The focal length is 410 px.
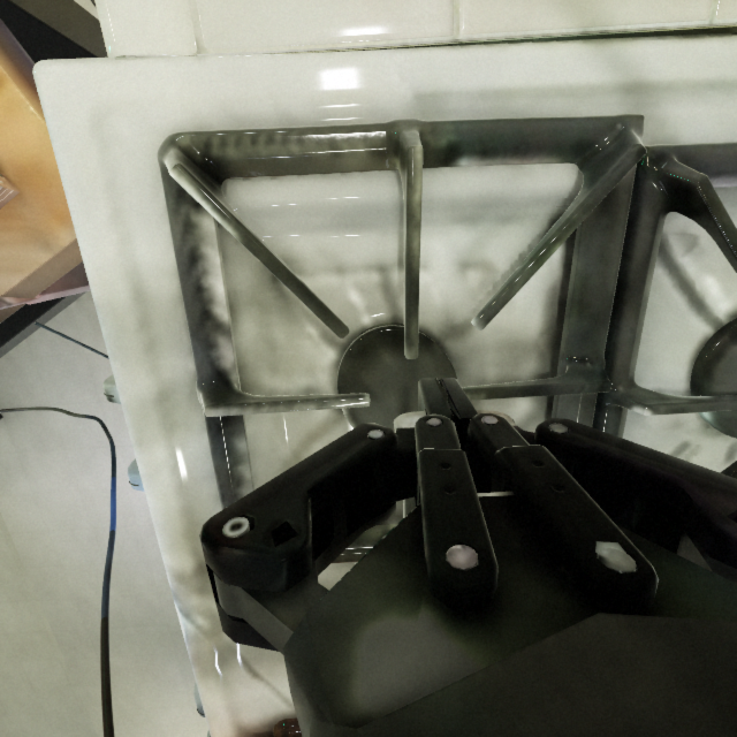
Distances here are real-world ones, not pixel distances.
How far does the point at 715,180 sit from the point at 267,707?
1.520 ft

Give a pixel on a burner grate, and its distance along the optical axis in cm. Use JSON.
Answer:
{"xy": [603, 232], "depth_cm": 21.0}

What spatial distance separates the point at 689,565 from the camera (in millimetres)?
75

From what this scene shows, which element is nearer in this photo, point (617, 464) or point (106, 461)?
point (617, 464)

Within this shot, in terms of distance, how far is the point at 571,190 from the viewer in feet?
0.692

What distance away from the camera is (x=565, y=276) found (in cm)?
24.0

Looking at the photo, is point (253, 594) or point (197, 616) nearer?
point (253, 594)

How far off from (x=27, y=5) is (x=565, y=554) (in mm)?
667

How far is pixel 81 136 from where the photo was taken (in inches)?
7.44

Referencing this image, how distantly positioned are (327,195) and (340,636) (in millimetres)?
193

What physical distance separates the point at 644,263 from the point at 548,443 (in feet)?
0.518

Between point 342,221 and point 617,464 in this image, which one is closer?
point 617,464

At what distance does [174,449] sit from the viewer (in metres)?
0.245

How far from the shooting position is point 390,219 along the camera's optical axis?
22.0 cm

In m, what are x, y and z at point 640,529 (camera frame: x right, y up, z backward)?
(0.070, -0.041, -0.105)

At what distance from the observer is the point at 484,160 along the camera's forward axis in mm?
200

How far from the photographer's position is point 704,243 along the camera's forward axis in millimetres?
237

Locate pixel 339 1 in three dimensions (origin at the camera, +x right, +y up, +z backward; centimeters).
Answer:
(-1.3, 15.7, -17.5)
